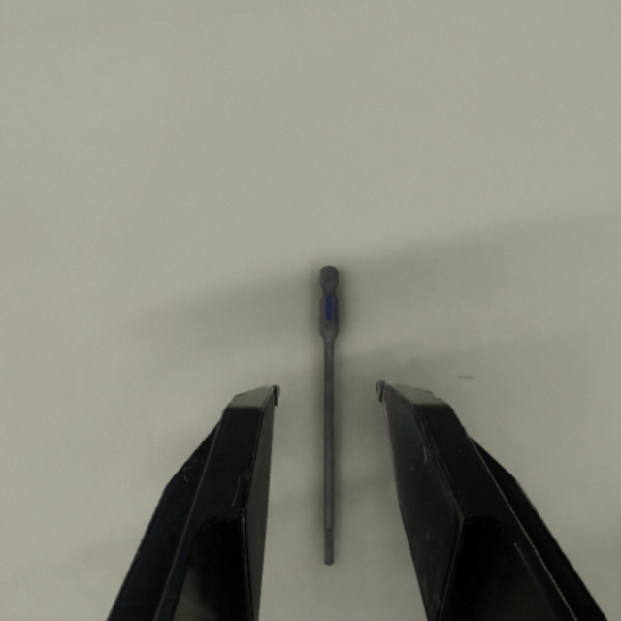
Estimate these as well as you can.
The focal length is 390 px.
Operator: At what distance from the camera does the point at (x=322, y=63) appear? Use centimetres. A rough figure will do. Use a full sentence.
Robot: The range from the camera to the point at (x=322, y=63) is 18 cm.
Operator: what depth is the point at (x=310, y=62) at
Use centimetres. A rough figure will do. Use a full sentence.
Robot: From the lens, the point at (x=310, y=62) is about 18 cm away.
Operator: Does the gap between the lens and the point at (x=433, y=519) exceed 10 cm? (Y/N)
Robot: N
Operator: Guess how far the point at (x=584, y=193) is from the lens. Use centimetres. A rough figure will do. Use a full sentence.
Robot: The camera is separated from the point at (x=584, y=193) by 17 cm.
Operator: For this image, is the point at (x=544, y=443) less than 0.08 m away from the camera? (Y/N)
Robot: N
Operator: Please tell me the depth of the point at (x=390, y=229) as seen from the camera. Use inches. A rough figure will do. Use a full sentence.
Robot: Looking through the camera, the point at (x=390, y=229) is about 6 in away.
